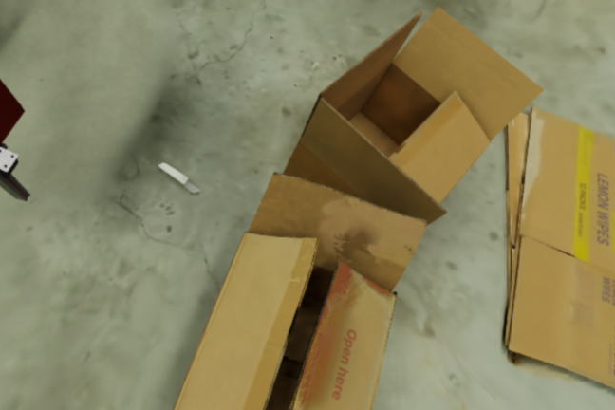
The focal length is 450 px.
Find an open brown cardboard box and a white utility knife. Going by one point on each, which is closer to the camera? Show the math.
Open brown cardboard box: at (277, 342), depth ~ 66.8 cm
White utility knife: at (169, 169), depth ~ 106.4 cm
Depths: 66.8 < 106.4
Closer: open brown cardboard box
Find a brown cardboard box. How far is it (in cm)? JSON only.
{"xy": [401, 137], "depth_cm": 119.0}
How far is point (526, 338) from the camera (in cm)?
103.9
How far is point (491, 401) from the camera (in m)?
0.991
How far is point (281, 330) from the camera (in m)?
0.676
